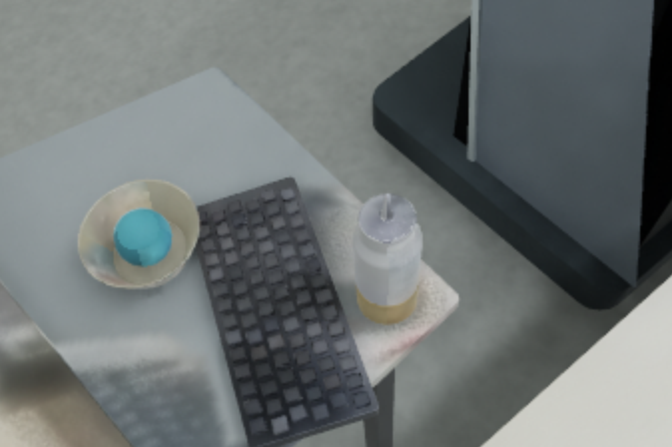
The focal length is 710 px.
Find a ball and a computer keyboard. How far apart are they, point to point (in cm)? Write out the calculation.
Ball: at (148, 244), depth ≈ 76.2 cm
Computer keyboard: at (280, 356), depth ≈ 71.2 cm
Difference in the image plane ≈ 17.9 cm
Depth difference = 76.2 - 71.2 = 5.0 cm
Distance = sqrt(difference in the image plane^2 + depth difference^2) = sqrt(17.9^2 + 5.0^2) = 18.6 cm
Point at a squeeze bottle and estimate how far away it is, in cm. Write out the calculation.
Position in the image: (379, 242)
Edge pixels: (353, 259), (420, 259)
Apparent size = 420 - 353 = 67 px
Actual size ≈ 5.9 cm
Distance from the camera = focal length * actual size / apparent size = 710 * 5.9 / 67 = 62.5 cm
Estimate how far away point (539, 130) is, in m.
1.204
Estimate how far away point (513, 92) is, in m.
1.196
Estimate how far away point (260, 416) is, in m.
0.692
